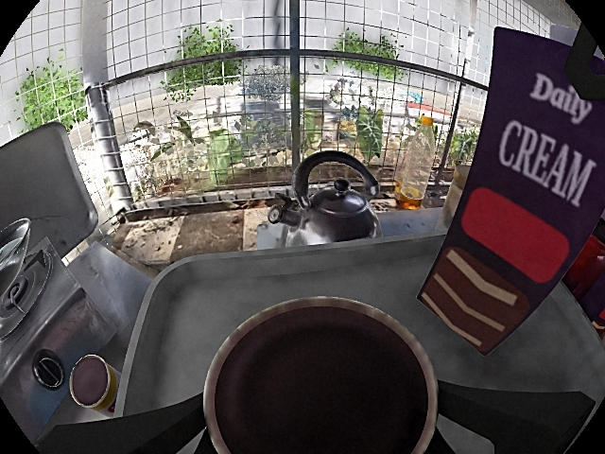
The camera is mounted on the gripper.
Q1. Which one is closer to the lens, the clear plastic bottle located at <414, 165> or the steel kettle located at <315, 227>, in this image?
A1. The steel kettle.

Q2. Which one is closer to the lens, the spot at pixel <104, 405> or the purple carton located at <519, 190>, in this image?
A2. The purple carton located at <519, 190>.

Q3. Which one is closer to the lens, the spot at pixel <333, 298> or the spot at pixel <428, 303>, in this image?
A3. The spot at pixel <333, 298>.

